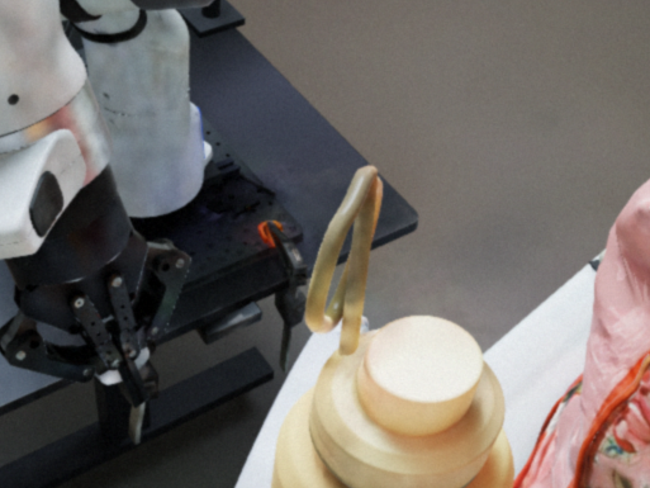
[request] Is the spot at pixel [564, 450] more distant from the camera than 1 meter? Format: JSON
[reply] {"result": false}
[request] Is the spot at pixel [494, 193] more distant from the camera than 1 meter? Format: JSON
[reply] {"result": true}
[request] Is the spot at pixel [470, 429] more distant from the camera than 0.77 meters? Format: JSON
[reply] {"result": false}
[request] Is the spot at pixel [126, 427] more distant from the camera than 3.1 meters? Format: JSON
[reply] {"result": false}
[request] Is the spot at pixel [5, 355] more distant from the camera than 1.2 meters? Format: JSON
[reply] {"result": false}
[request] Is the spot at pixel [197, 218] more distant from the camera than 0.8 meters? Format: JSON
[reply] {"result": true}
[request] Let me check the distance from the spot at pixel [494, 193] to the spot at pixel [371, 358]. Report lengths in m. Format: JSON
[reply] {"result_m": 2.180}
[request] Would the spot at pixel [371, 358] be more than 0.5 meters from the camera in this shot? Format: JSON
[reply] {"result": false}
